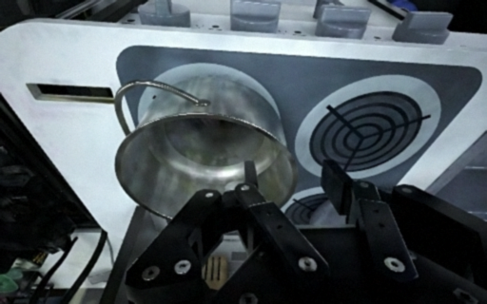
gripper-frame up/down to point <152, 194>	down by 2.5 centimeters
point <152, 194> left-right relation to gripper	left
point <218, 281> L/R of the gripper	left
end effector aim correction toward point <199, 55>	left by 6.1 centimeters / up by 7.8 centimeters
wrist cam up-down from the tool axis to point <218, 281>	down by 18.2 centimeters
